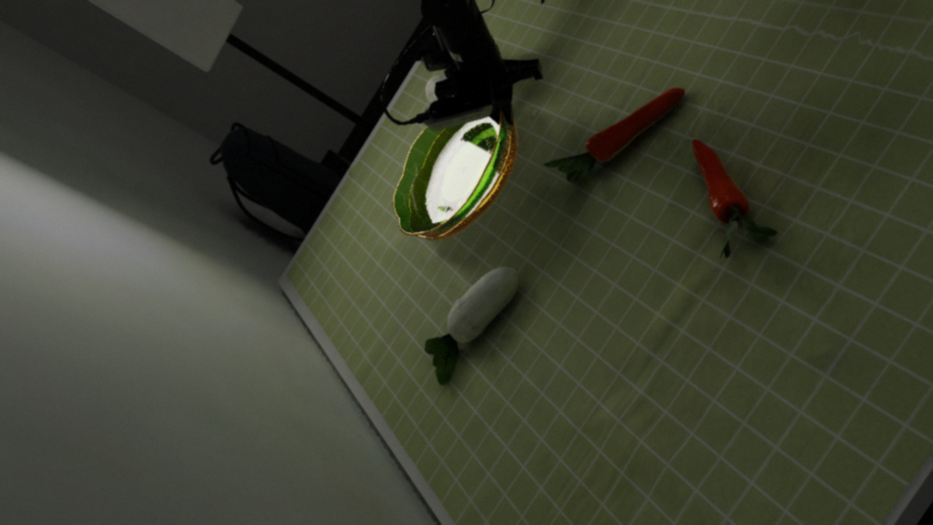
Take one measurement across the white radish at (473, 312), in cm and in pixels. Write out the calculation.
True size ~ 17.2 cm
Opposite edges: (434, 366), (508, 267)
Apparent size = sqrt((508 - 434)**2 + (366 - 267)**2) = 124 px
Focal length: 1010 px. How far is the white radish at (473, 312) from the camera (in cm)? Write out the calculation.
Depth = focal length * true size / apparent size = 1010 * 17.2 / 124 = 140.1 cm
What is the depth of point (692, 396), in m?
1.03
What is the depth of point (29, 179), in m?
1.68
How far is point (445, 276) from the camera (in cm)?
151.7
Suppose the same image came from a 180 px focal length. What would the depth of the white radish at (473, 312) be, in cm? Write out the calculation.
Depth = focal length * true size / apparent size = 180 * 17.2 / 124 = 25.0 cm
